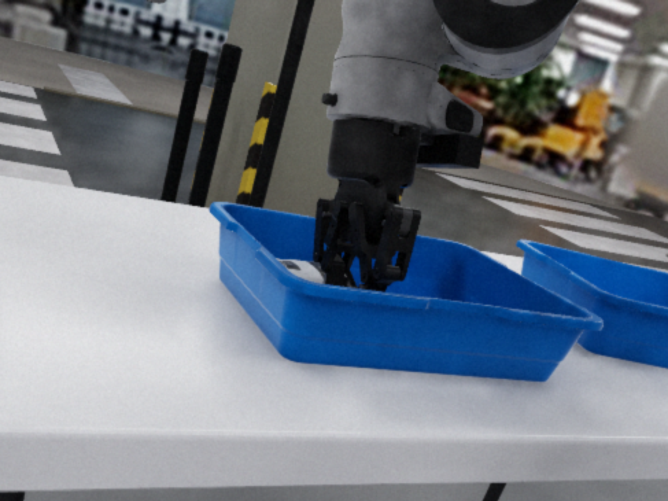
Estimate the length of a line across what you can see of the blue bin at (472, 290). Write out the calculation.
True size ~ 33.7 cm
Opposite edges: (219, 275), (580, 336)
Apparent size = sqrt((580 - 219)**2 + (336 - 275)**2) = 366 px
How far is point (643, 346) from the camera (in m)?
0.846
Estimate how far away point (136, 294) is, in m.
0.662
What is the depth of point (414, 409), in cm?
57.7
